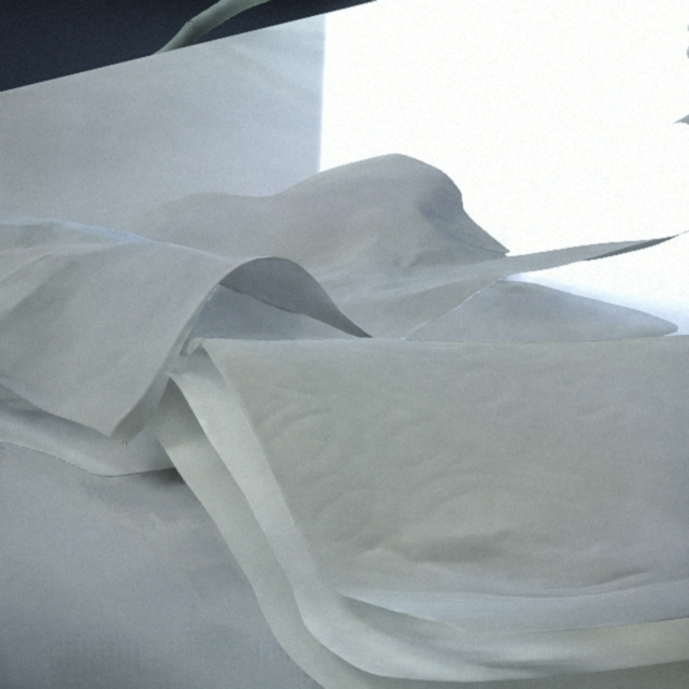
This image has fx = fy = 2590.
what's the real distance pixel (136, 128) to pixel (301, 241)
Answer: 7.3 inches.
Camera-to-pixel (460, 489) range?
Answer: 21.5 inches.
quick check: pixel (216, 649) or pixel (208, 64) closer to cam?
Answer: Pixel (216, 649).
